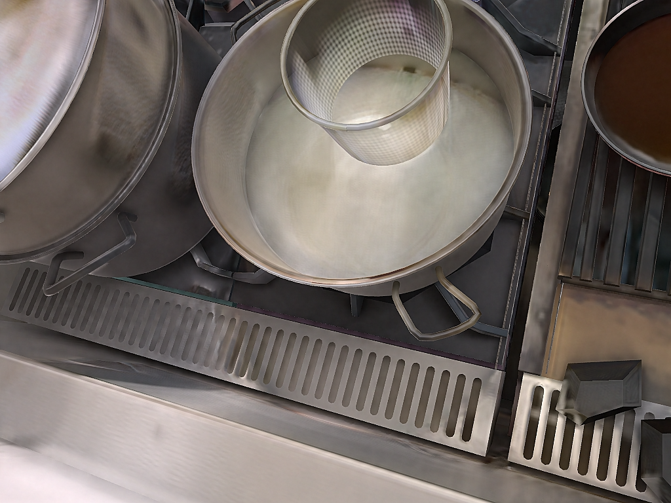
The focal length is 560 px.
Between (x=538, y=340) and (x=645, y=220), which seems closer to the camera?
(x=645, y=220)

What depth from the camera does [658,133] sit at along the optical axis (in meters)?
0.498

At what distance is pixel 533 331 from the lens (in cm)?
55.9

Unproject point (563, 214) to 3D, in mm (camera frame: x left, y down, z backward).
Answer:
(-233, -38, -573)

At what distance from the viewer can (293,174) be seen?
1.854 feet

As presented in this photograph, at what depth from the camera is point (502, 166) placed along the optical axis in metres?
0.500

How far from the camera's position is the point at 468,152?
0.513 metres

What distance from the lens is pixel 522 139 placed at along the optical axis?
0.423 metres

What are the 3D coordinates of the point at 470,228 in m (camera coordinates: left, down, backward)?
(-0.101, -0.017, -0.419)

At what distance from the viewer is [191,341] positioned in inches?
24.82

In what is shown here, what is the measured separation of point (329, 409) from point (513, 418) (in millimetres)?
200

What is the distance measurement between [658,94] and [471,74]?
16.7 cm

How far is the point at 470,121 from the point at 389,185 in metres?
0.094

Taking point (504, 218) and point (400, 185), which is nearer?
point (400, 185)

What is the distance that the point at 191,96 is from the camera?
529mm

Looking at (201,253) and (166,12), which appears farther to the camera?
(201,253)

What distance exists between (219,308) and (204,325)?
0.027 meters
